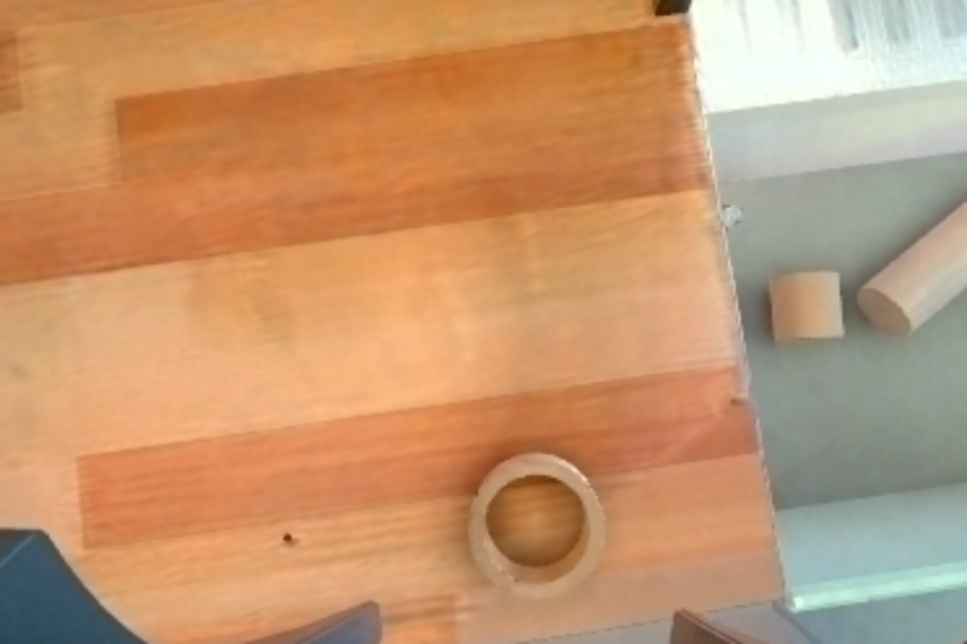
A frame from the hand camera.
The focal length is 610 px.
Quick one: fingertip distance to the wooden ring at (552, 580)?

1.3 in.

Estimate the left/right move needed to align the gripper with the short cylinder at (796, 297).

Right by 4.7 in.

Using the camera on my hand, how far up or down is the short cylinder at (796, 297) from where I point?

Up by 1.0 in.

How much distance separates the camera from the long pale wooden cylinder at (947, 250)?

10.6 in.

Quick one: fingertip distance to the point at (692, 86)?

6.9 in.

Would you say the point at (11, 149) is less than 6.8 in from the gripper's fingertips? Yes or no?

No.

For alignment with the long pale wooden cylinder at (947, 250), how much vertical motion in the tool frame does the gripper need?

Up by 1.8 in.

